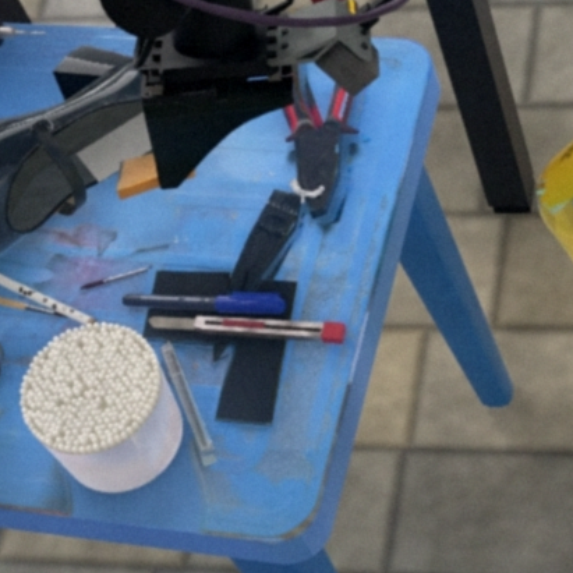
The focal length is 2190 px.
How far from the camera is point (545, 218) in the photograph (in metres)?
1.990

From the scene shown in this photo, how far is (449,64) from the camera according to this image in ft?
6.656

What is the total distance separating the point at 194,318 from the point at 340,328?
4.54 inches

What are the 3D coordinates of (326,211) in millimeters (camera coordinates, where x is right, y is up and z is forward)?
(30, 56, 1627)

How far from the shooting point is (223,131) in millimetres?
1470

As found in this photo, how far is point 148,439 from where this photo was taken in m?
1.509

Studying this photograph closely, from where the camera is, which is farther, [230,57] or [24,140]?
[24,140]

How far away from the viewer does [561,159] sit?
1.970 metres

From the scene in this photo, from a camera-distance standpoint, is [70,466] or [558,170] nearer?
[70,466]

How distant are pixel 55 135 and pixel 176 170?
0.219 meters

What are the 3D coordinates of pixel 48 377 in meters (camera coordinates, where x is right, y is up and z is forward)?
(-0.165, -0.063, 1.523)

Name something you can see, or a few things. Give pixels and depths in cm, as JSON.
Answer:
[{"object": "orange block", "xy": [141, 167], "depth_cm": 152.9}]

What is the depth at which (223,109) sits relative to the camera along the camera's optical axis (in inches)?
57.07

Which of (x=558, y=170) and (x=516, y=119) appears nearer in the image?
(x=558, y=170)

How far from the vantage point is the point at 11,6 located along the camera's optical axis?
210.9 centimetres

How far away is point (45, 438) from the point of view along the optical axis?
1.497 m

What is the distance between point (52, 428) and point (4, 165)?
0.764ft

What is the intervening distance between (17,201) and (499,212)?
2.259 ft
